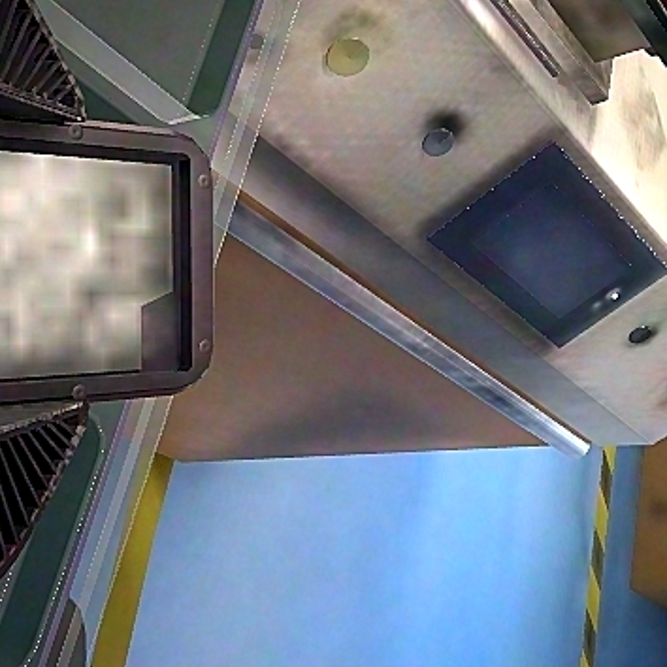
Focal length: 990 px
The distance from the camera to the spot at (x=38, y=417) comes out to 17.5 cm.
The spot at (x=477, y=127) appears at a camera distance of 53.1 cm.
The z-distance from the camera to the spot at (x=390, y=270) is 61.6 cm.
